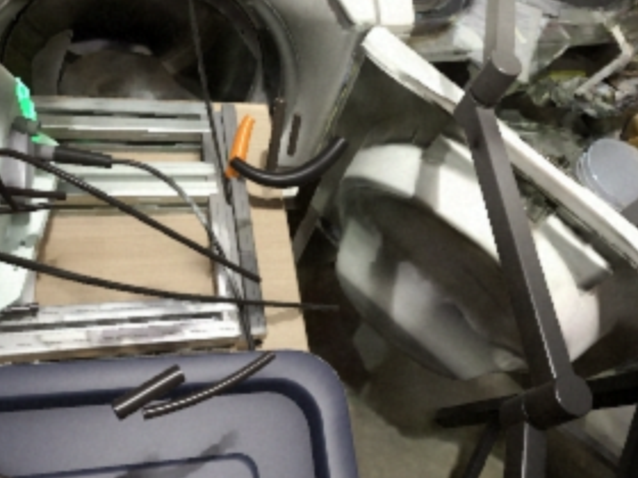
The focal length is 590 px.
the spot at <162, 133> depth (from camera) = 58 centimeters
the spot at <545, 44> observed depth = 156 centimeters
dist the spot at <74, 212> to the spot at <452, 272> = 48 centimeters
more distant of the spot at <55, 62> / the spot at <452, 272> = the spot at <55, 62>
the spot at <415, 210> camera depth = 73 centimeters
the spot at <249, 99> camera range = 108 centimeters
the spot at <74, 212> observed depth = 54 centimeters
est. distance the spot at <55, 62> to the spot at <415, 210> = 85 centimeters
